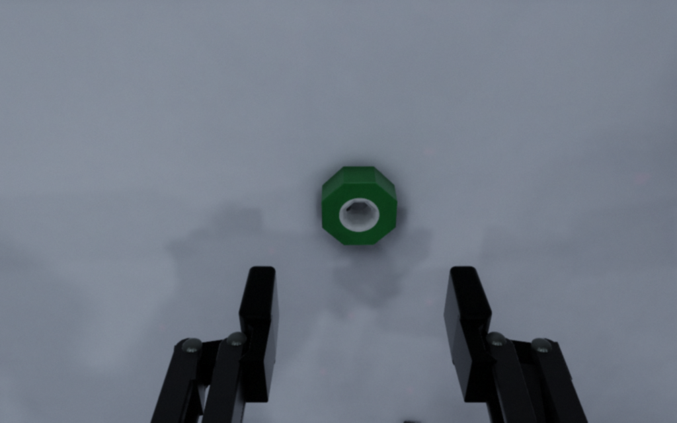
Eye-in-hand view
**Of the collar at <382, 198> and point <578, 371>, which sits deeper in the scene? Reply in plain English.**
It's point <578, 371>.

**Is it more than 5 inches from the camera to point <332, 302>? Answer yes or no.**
Yes.

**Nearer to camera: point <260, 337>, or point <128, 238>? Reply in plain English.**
Point <260, 337> is closest.

